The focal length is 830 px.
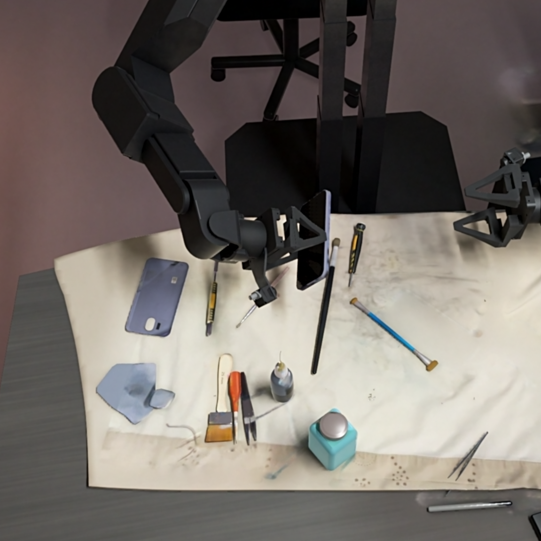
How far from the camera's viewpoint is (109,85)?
1.33 metres

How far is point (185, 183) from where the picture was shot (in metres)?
1.21

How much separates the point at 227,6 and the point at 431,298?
1198mm

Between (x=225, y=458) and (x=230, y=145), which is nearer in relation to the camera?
(x=225, y=458)

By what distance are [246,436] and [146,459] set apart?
0.15 m

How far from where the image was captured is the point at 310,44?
271.0 cm

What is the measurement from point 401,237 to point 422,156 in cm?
78.8

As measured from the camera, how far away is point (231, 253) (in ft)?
4.01

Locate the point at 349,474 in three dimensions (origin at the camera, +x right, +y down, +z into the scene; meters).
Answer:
(0.118, 0.304, 1.242)

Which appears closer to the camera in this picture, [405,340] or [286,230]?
[286,230]

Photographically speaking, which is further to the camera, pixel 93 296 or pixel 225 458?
pixel 93 296

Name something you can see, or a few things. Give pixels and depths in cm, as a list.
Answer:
- blue-grey phone back cover (154,285): 143.8 cm
- turquoise bottle (325,449): 119.6 cm
- slim silver-grey pen (442,507): 120.9 cm
- flat blue-grey slab (133,390): 132.7 cm

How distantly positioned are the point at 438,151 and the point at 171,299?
1.07 metres

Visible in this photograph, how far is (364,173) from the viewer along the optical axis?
197.7 cm

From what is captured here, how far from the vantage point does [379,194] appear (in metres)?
2.15

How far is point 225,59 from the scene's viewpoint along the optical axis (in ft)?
8.80

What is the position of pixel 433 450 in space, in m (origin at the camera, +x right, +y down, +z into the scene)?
(0.247, 0.272, 1.263)

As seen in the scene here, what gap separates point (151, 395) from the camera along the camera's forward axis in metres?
1.32
